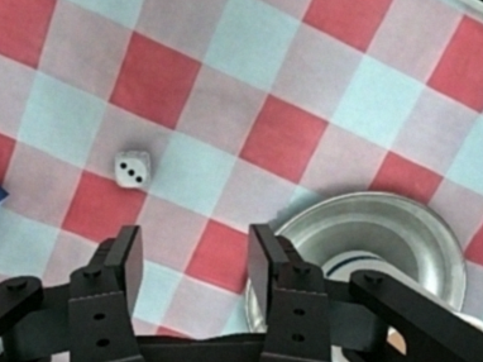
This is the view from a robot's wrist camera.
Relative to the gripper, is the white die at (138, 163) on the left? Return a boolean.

True

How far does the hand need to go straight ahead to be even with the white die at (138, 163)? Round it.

About 7 centimetres.

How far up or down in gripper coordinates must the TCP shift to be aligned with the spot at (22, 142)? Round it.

3 centimetres up.

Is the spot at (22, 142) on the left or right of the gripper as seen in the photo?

Left.

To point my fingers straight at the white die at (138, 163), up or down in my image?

Up.

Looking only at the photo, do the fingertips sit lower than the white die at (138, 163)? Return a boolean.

True.

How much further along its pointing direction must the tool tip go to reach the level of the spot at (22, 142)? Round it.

About 9 centimetres.

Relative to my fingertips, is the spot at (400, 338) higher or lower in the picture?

Lower.

